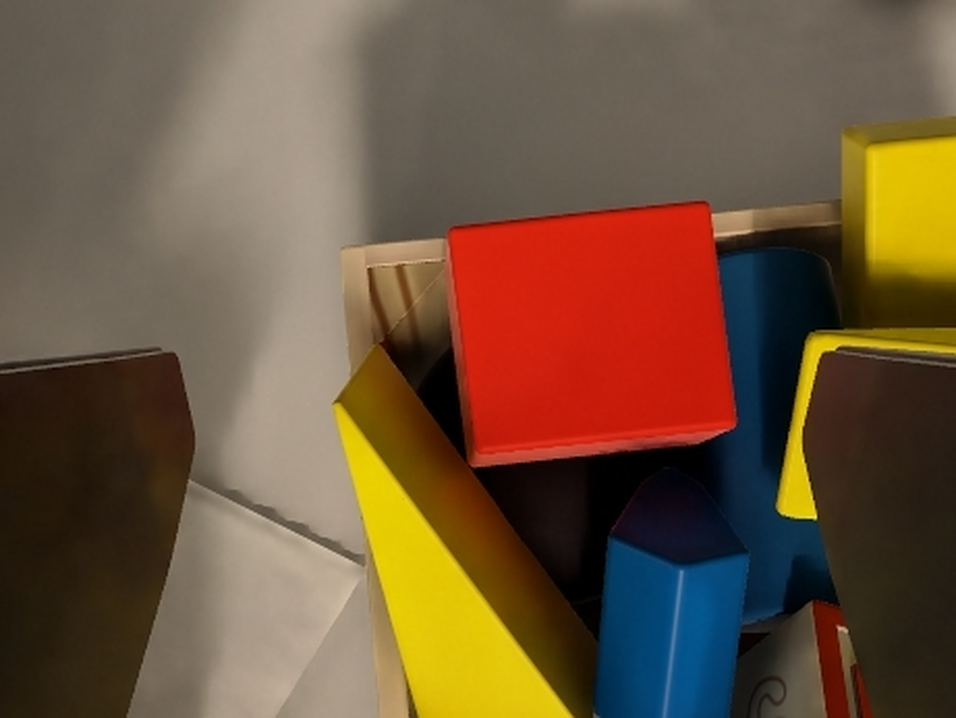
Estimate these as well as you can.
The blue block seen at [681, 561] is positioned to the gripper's right.
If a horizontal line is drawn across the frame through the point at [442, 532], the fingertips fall above it.
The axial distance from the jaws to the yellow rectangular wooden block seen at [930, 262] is 3.3 inches.
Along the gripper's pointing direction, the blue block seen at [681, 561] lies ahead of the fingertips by 1.4 inches.
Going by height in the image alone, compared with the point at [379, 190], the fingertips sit lower.
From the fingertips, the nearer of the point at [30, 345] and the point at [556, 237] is the point at [556, 237].
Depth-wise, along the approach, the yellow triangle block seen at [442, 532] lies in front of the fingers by 1.6 inches.
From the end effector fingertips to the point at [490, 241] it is 3.2 inches.
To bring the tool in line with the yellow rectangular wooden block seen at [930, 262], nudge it right.
